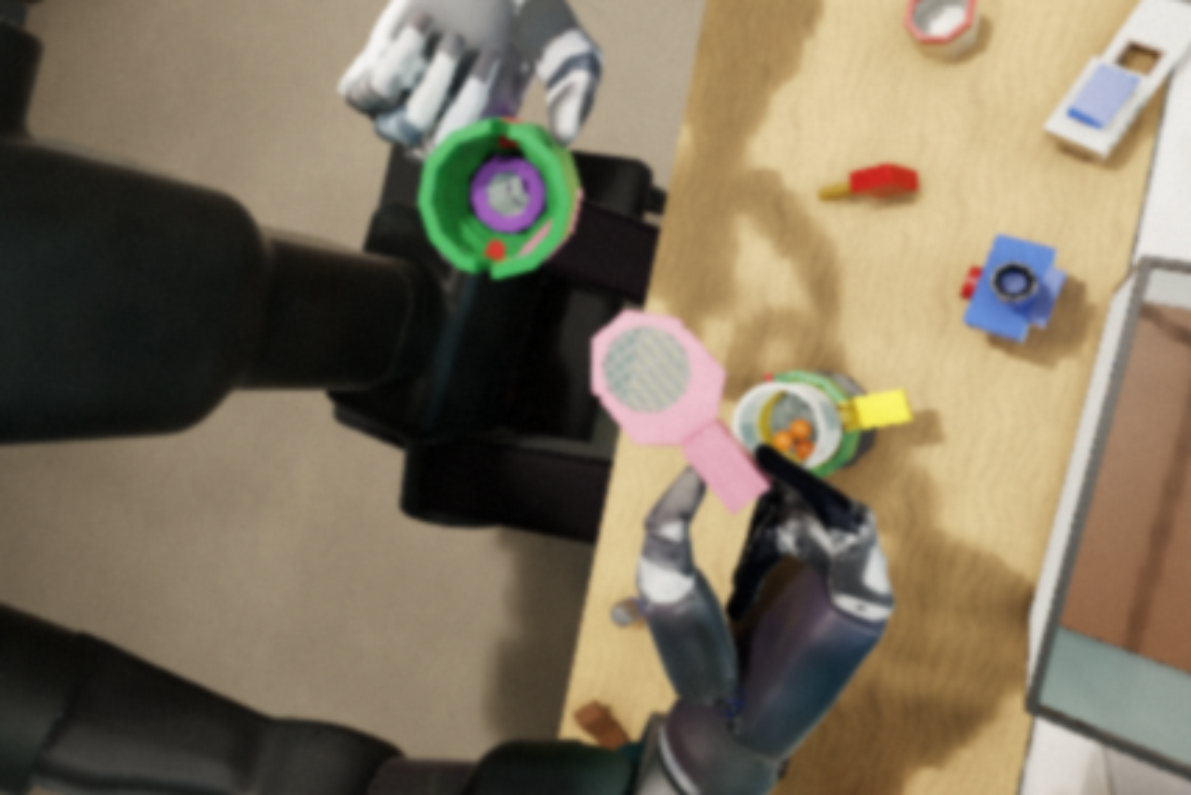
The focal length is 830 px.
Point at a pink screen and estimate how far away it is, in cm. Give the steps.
Pixel: (662, 355)
Edges: (608, 323), (755, 497)
Size in pixels = sqrt((755 - 608)^2 + (497 - 323)^2) = 228 px
Actual size ≈ 8.5 cm
Distance = focal length * actual size / size in pixels = 830 * 8.5 / 228 = 30.9 cm
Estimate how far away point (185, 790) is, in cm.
48.3
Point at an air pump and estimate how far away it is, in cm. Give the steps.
Pixel: (1002, 308)
Edges: (995, 337), (1028, 239)
Size in pixels = sqrt((1028 - 995)^2 + (337 - 239)^2) = 103 px
Actual size ≈ 5.3 cm
Distance = focal length * actual size / size in pixels = 830 * 5.3 / 103 = 42.7 cm
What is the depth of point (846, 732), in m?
0.52
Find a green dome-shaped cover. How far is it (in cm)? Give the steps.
Pixel: (436, 205)
Edges: (442, 250), (553, 139)
Size in pixels = sqrt((553 - 442)^2 + (250 - 139)^2) = 157 px
Actual size ≈ 6.4 cm
Distance = focal length * actual size / size in pixels = 830 * 6.4 / 157 = 33.8 cm
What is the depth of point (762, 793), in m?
0.37
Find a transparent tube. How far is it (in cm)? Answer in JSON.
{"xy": [506, 188], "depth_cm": 38.0}
